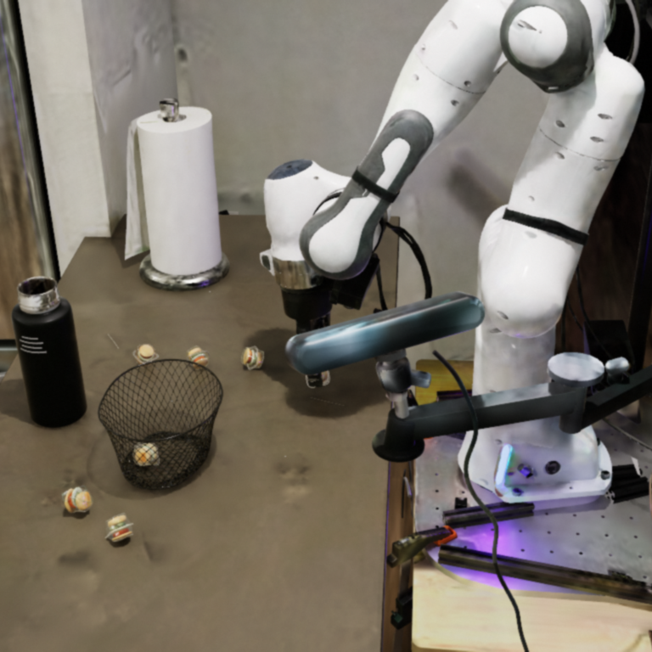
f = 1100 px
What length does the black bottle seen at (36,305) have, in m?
0.24 m
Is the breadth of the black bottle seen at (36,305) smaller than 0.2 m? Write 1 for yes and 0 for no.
1
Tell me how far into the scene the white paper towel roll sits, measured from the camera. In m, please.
1.96 m
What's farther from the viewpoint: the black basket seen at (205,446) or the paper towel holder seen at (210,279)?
The paper towel holder
